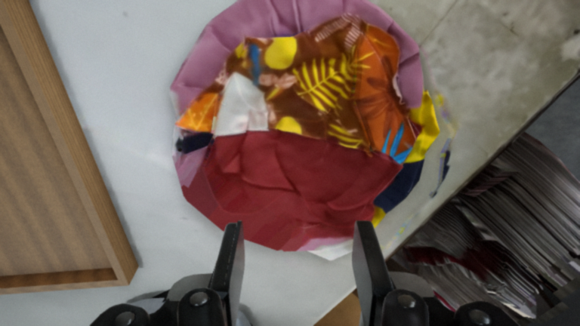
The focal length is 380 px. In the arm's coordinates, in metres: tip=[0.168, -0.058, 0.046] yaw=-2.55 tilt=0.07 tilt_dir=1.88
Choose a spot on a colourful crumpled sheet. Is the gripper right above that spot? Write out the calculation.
Colourful crumpled sheet: pixel (251, 91)
Spot straight below the gripper: (298, 107)
Offset right in the image ~ -0.034 m
Offset up in the image ~ 0.013 m
Image right, in the arm's axes = (cos(yaw), sin(yaw)) = (cos(-2.55), sin(-2.55)) = (-0.830, -0.558)
Image up, in the arm's axes = (-sin(yaw), cos(yaw)) = (0.558, -0.830)
Move = offset right * image right + offset up * image up = -0.034 * (-0.830, -0.558) + 0.013 * (0.558, -0.830) = (0.035, 0.008) m
Target = tip + move = (0.168, -0.058) + (0.035, 0.008) = (0.203, -0.050) m
Length of the move = sqrt(0.035**2 + 0.008**2) = 0.036 m
Lined up (within 0.02 m)? 0.036 >= 0.02, so no
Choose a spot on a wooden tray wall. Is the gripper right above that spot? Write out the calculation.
Wooden tray wall: pixel (32, 54)
Spot straight below the gripper: (298, 107)
Offset right in the image ~ -0.181 m
Offset up in the image ~ 0.039 m
Image right, in the arm's axes = (cos(yaw), sin(yaw)) = (cos(-2.55), sin(-2.55)) = (-0.830, -0.558)
Image up, in the arm's axes = (-sin(yaw), cos(yaw)) = (0.558, -0.830)
Move = offset right * image right + offset up * image up = -0.181 * (-0.830, -0.558) + 0.039 * (0.558, -0.830) = (0.172, 0.069) m
Target = tip + move = (0.168, -0.058) + (0.172, 0.069) = (0.340, 0.011) m
Length of the move = sqrt(0.172**2 + 0.069**2) = 0.185 m
Lined up (within 0.02 m)? 0.185 >= 0.02, so no
